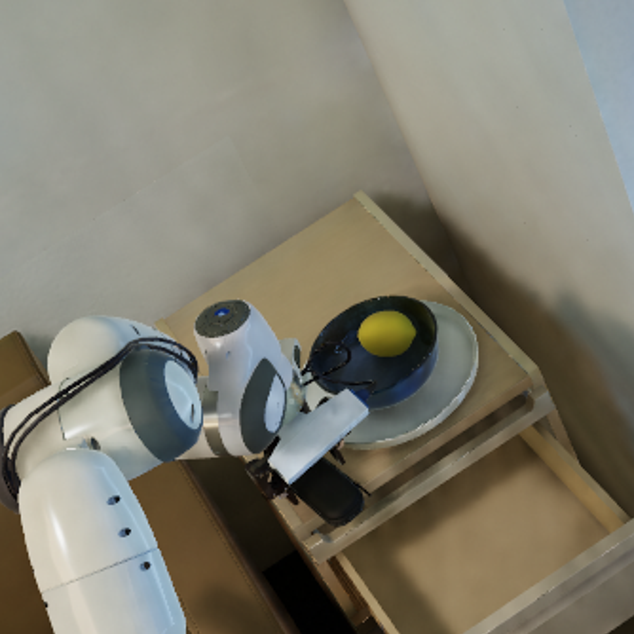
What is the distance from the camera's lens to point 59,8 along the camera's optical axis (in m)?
2.270

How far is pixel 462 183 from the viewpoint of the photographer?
2.452 metres

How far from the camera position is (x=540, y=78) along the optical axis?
1.837 metres

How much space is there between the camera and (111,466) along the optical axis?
1.432 meters

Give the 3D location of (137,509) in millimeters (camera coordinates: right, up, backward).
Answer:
(-157, -169, -1431)

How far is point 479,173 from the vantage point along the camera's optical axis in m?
2.327

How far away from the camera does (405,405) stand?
7.308 feet

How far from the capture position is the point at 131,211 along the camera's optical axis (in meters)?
2.484

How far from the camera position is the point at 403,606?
2.233 metres

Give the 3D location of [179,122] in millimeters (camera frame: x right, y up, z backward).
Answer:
(-207, 292, -2441)

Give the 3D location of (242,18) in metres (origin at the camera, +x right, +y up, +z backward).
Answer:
(-0.111, 0.440, -2.397)

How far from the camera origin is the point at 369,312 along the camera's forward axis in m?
2.309

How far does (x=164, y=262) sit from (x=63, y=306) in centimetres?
17.1
